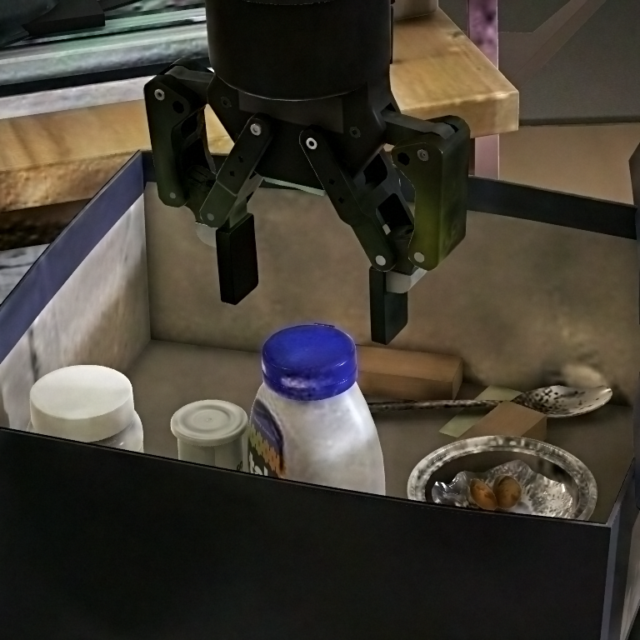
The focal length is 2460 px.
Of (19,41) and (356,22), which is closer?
(356,22)

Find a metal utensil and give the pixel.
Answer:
(547, 402)

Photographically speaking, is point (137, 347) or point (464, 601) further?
point (137, 347)

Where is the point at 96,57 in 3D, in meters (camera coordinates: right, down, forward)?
(-0.134, -0.157, 1.467)

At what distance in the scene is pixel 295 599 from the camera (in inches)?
41.26

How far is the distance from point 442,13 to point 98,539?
0.63m

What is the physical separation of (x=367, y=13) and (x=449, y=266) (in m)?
0.33

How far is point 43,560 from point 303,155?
0.22 meters

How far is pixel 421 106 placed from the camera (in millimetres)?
1473

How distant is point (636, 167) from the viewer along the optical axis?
1.25 metres

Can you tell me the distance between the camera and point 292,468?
106.6 cm

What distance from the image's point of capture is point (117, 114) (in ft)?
4.83

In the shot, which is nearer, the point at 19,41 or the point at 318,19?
the point at 318,19

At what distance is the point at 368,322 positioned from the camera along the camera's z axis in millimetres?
1297

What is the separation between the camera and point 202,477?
3.376ft

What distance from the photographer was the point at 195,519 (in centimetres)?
104.2

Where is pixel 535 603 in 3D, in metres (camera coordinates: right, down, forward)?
(0.089, 0.117, 1.011)

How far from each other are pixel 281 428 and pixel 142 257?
26.4 cm
